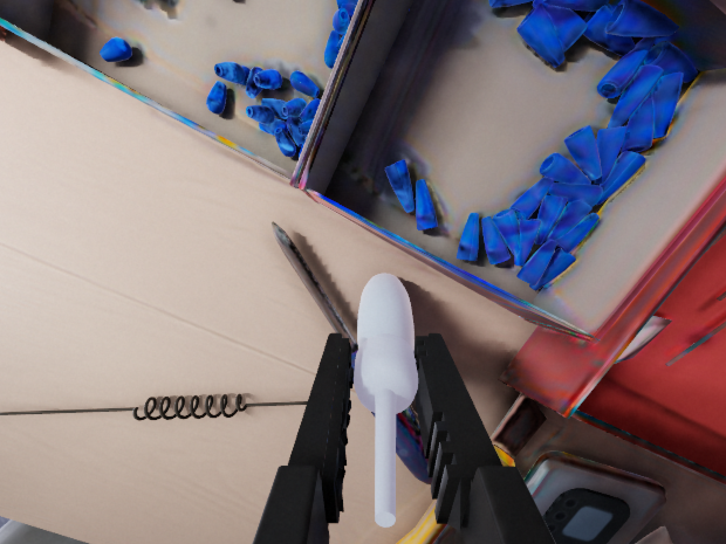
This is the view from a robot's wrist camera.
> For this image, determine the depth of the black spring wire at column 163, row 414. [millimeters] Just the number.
139
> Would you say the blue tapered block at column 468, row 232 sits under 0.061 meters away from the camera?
no
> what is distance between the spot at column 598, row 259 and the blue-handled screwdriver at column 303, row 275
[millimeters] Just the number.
120
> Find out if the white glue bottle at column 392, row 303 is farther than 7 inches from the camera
no
